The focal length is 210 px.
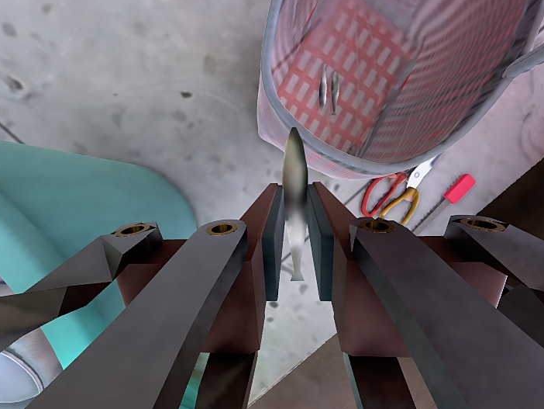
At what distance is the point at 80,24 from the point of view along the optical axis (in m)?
0.338

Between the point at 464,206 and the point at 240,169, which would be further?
the point at 464,206

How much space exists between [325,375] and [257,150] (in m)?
0.614

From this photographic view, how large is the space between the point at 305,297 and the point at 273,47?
16.75 inches

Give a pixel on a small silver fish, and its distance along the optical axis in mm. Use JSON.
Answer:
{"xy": [295, 211], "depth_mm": 103}

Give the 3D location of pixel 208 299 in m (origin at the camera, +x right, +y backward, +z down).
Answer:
(-0.007, -0.024, 0.011)

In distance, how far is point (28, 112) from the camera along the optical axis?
357mm

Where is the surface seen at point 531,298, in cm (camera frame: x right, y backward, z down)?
(36.3, -28.1, 13.2)

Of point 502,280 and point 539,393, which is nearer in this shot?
point 539,393

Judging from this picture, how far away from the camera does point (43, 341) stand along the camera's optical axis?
0.695 ft

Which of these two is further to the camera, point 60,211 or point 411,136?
point 411,136

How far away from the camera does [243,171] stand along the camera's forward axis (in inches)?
15.13

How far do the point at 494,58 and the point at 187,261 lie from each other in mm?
331

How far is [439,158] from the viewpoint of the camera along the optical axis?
0.384 m

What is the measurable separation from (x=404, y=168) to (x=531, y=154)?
17.31 inches

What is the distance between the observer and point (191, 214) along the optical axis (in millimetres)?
382

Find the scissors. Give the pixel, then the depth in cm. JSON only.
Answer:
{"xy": [413, 195], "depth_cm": 39.2}

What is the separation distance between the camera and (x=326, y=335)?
0.452 meters

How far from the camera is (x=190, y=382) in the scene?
0.414m
